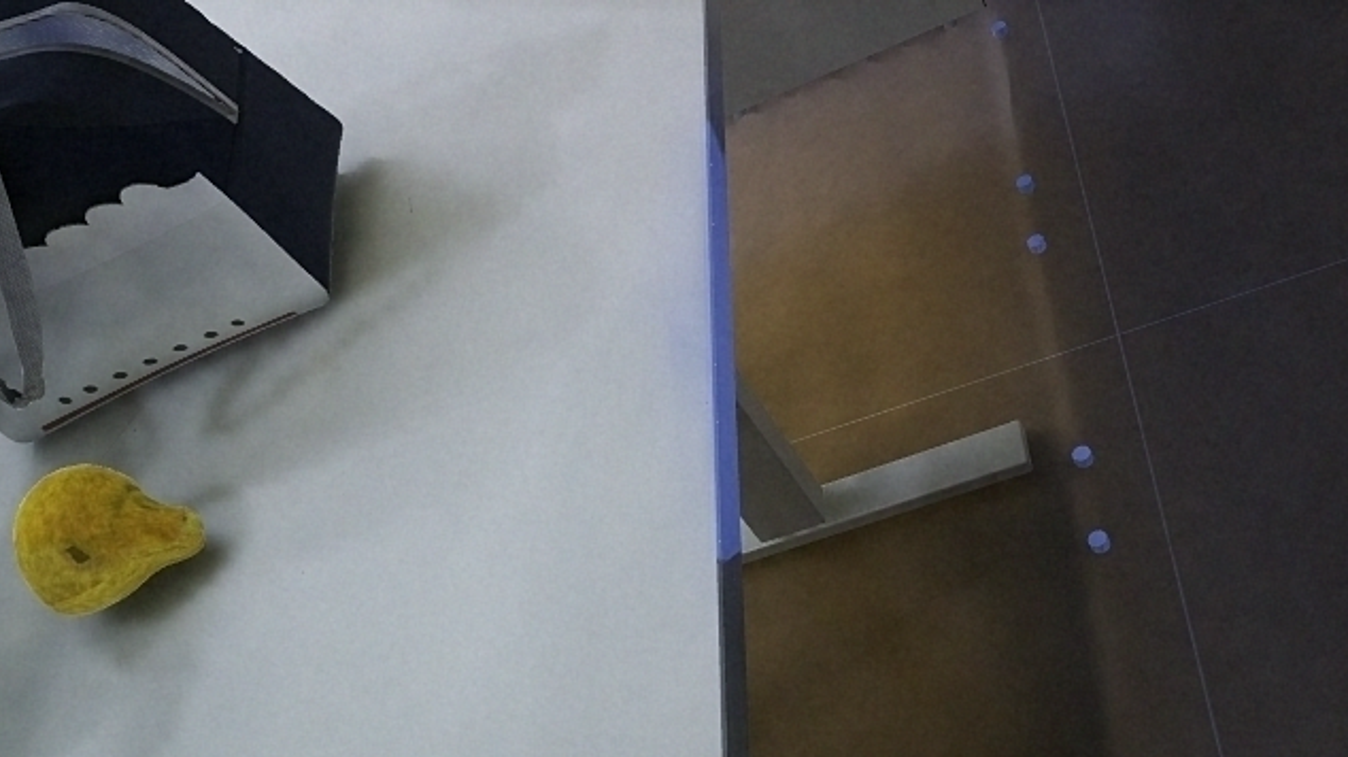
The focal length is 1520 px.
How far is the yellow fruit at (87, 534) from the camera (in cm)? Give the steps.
True size ≈ 6.8 cm
Opposite edges: (22, 576), (148, 497)
Size in the image = √((148 - 22)² + (576 - 497)²) = 149 px
Depth = focal length × true size / size in the image = 1520 × 6.8 / 149 = 69.4 cm
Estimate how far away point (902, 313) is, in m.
1.736
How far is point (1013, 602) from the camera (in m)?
1.427
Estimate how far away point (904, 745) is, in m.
1.393
